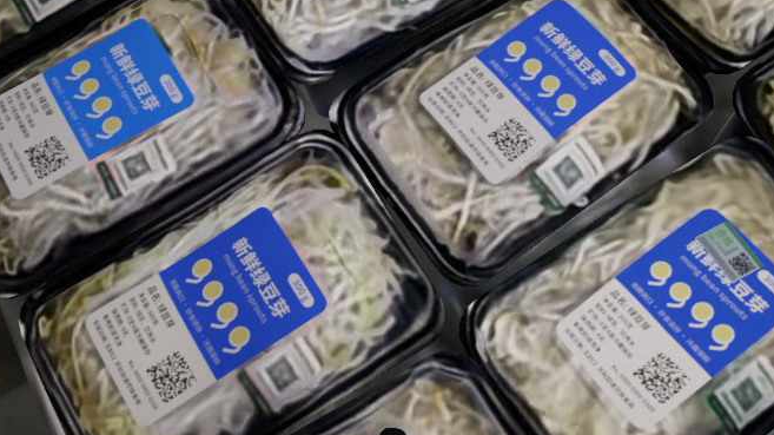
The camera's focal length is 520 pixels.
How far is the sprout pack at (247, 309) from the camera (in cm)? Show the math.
Real size ≈ 18.4 cm
Opposite edges: (59, 420), (394, 223)
Apparent size = √((394 − 59)² + (420 − 223)²) = 389 px
Depth = focal length × real size / apparent size = 520 × 18.4 / 389 = 24.6 cm
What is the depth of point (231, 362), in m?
0.234
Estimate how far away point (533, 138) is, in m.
0.255
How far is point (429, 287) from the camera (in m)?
0.250
